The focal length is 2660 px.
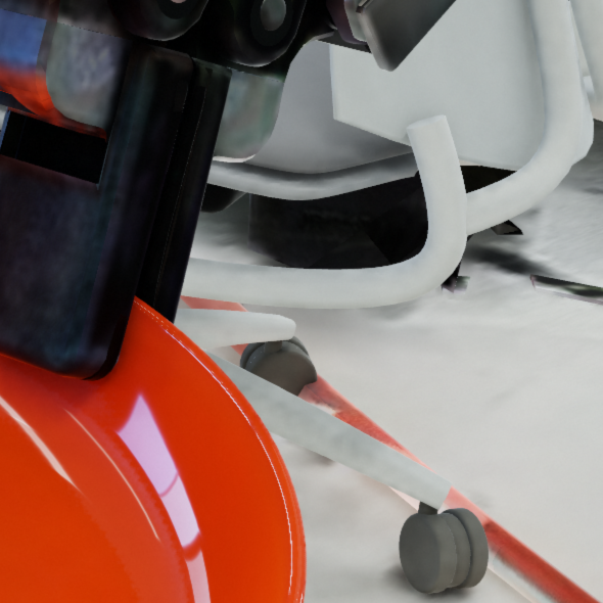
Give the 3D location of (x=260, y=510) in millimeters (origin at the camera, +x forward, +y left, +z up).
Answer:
(263, 4, -21)

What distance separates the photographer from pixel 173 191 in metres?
0.29

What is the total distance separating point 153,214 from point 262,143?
0.84 inches

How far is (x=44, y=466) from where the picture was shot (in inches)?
11.60

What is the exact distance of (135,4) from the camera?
283mm

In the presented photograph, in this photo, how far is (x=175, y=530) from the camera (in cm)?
27.8

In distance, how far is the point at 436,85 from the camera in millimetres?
1831

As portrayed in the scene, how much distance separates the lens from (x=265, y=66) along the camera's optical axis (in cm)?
30.7

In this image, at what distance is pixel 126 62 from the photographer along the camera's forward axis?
0.29 metres

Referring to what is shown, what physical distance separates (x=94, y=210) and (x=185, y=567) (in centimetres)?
4.3

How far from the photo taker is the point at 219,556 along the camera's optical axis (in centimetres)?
26.8

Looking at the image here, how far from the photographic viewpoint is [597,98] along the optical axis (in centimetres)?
203.6

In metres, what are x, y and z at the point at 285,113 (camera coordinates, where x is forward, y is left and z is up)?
(1.845, 0.011, 0.130)

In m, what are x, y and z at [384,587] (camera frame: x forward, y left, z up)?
(2.162, -0.068, -0.232)

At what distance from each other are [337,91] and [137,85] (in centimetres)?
150.7
